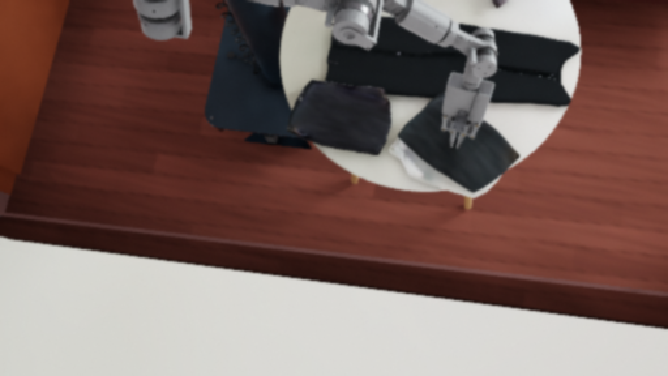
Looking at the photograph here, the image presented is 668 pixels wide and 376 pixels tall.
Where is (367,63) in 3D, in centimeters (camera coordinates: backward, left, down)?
(-169.0, -9.1, -33.9)

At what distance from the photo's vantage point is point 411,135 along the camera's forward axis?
156.2 centimetres

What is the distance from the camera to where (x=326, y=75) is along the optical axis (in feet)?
5.55

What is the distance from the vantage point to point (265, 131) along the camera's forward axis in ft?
7.30

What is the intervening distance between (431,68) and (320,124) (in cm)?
33.8

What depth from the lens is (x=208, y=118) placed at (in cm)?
226.6

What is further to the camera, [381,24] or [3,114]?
[3,114]

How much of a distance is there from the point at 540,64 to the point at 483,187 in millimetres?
379

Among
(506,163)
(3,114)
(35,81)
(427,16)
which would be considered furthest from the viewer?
(35,81)

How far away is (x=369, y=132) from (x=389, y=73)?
0.20 metres

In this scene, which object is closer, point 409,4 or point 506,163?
point 409,4

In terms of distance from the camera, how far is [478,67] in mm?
1181

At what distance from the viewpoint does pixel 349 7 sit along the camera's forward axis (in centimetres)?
103.7

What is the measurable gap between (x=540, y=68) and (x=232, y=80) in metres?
1.14

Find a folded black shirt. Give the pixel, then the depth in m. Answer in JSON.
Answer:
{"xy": [351, 119], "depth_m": 1.605}

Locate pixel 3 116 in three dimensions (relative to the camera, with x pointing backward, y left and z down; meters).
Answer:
(-2.433, 1.297, -0.279)

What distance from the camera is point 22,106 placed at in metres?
2.55

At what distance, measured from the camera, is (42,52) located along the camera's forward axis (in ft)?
8.66
